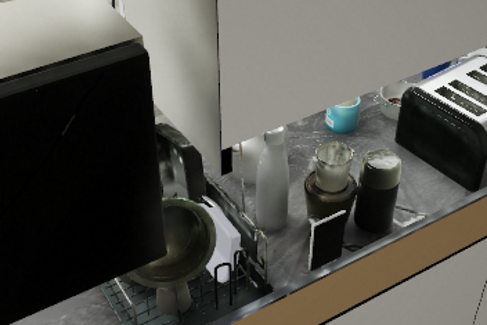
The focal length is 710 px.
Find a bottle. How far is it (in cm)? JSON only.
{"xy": [271, 176], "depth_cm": 148.0}
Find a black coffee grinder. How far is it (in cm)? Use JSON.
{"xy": [386, 170], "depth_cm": 145.7}
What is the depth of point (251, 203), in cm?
164.9
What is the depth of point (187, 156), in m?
1.42
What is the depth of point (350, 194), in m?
1.49
